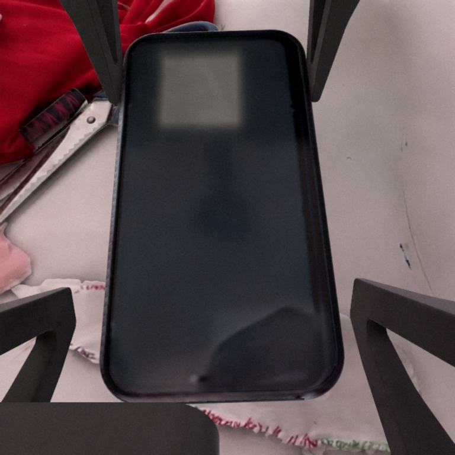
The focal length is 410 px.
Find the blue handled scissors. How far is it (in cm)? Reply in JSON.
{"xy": [50, 152], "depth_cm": 29.5}
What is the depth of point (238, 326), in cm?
13.9
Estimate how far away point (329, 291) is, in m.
0.14
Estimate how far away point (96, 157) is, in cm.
30.2
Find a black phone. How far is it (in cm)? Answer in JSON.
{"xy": [250, 277], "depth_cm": 14.5}
